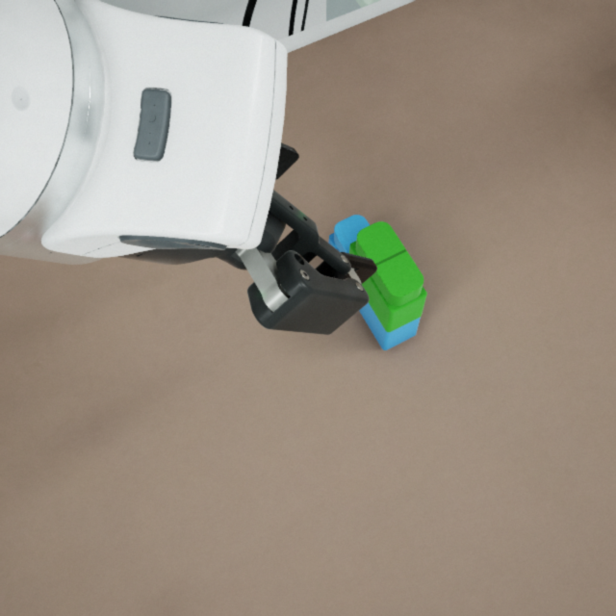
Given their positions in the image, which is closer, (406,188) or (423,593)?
(423,593)

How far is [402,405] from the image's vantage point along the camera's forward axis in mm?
593

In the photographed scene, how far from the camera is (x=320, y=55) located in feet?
2.38

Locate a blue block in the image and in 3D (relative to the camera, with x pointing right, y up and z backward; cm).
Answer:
[391,341], at (6.3, -2.5, -59.6)

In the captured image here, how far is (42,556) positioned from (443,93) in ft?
1.66

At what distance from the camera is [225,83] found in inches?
8.81

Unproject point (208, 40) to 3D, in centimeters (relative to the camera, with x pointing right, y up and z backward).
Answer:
(-2.9, 7.7, -22.6)

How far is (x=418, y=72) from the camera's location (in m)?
0.72

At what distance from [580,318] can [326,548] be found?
0.876ft

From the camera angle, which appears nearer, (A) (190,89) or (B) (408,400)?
(A) (190,89)

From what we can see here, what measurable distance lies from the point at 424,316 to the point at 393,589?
207 millimetres

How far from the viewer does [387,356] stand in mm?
609

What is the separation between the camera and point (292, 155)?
0.43 m

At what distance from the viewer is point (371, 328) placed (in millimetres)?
614

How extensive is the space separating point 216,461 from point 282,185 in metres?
0.24

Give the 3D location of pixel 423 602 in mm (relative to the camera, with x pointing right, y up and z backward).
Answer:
(80, -202, -538)

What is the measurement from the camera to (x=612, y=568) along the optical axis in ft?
1.78
